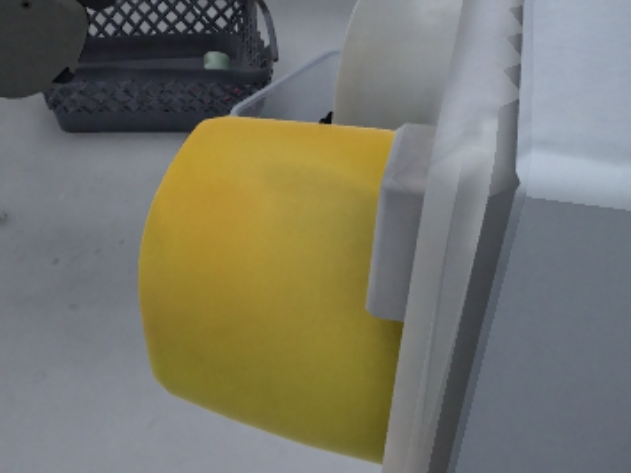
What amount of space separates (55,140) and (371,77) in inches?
20.93

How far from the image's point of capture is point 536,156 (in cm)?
6.7

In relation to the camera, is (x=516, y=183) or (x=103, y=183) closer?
(x=516, y=183)

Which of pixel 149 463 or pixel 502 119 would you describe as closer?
pixel 502 119

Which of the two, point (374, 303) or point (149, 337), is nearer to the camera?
point (374, 303)

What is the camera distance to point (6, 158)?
2.017ft

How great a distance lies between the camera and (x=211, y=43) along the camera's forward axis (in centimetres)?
73.7

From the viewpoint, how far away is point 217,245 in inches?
4.20

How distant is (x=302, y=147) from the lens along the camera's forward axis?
117 millimetres

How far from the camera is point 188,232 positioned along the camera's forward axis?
0.352ft

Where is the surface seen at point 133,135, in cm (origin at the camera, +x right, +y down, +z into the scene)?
(-14.8, -8.2, 64.6)

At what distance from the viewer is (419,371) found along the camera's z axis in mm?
81

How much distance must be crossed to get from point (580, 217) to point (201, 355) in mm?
61

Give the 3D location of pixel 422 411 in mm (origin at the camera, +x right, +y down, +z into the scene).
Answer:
(11, 18, 84)

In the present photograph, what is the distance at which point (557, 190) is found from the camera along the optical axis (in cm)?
6.6

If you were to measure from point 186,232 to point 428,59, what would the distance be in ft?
0.218

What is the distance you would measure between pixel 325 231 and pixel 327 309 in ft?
0.034
